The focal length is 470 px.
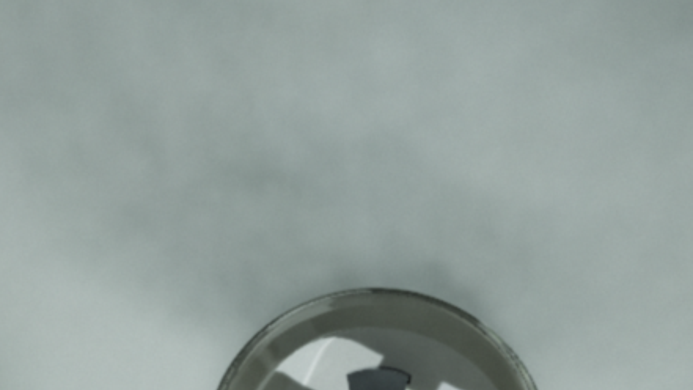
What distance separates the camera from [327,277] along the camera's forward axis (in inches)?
6.54

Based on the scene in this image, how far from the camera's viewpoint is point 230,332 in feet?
0.548

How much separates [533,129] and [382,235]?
0.064 m

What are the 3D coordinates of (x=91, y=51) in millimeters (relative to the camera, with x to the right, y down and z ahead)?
(-84, -47, 157)

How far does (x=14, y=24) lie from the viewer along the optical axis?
0.512 feet

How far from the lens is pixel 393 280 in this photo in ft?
0.547

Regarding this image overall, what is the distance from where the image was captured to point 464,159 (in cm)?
16.4

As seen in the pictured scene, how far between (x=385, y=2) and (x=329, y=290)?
100 mm

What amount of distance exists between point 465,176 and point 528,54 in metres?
0.047

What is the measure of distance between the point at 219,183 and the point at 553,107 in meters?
0.118

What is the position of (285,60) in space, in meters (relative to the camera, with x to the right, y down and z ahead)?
(-0.020, -0.045, 0.159)

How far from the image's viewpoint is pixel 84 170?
16.1 centimetres

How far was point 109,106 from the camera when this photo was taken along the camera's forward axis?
0.159 meters

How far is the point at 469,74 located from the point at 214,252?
4.20 inches

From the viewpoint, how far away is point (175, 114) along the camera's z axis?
0.160 metres

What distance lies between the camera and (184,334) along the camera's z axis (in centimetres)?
16.7

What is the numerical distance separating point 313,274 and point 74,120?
0.095 metres

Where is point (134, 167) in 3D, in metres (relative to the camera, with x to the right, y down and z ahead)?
(-0.072, -0.009, 0.161)
